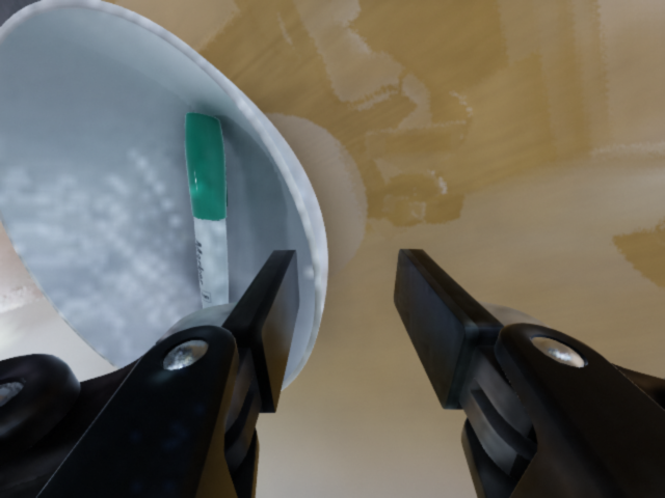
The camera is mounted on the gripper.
Query: Pick the nearer of pixel x=158, y=80 and pixel x=125, y=131.
Result: Looks like pixel x=158, y=80.
Query: distance from camera to pixel x=92, y=22? No need to be exact.
Result: It's about 7 cm away.
Query: What's the distance from my viewpoint to the green marker at x=212, y=253? No need to be exact.
Result: Looks like 13 cm.
